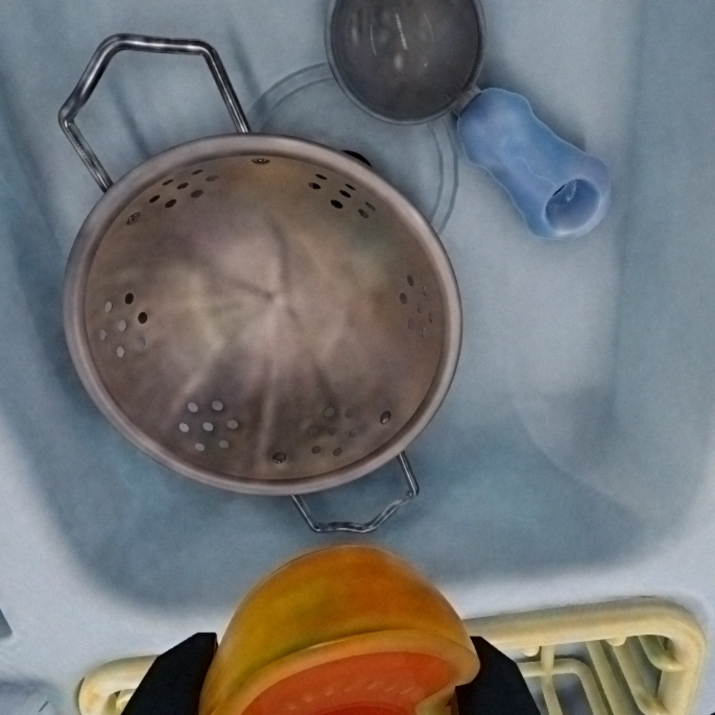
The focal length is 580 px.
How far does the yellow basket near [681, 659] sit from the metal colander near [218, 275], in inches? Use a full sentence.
The vector from the metal colander near [218, 275] to the yellow basket near [681, 659] has a length of 6.9 in.
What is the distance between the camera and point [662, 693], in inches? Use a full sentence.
The distance between the lens and point [662, 693] is 7.2 in.
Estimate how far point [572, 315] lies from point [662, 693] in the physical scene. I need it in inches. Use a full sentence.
distance from point [662, 693] to point [572, 315] is roughly 4.8 in
